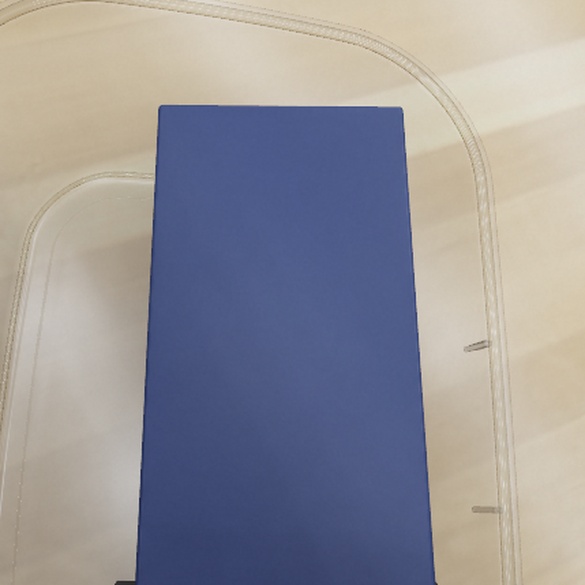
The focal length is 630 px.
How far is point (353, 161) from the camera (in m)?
0.14
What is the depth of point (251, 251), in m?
0.13
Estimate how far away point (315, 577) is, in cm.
11.4
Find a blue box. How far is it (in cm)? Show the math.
Position in the image: (277, 288)
Opposite edges: (143, 419), (425, 430)
Span in pixels = √((425 - 143)² + (430 - 419)²) = 282 px
Actual span ≈ 5.4 cm
Distance from the camera = focal length × actual span / span in pixels = 630 × 5.4 / 282 = 12.1 cm
